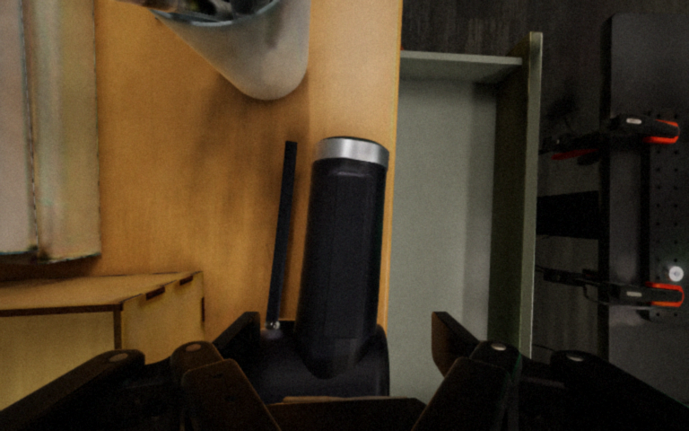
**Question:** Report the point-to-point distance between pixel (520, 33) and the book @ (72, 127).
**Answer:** 150.5 cm

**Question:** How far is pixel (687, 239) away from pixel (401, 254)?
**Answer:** 39.9 cm

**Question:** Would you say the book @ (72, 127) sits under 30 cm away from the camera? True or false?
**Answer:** true

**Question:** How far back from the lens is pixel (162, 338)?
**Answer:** 15.1 cm

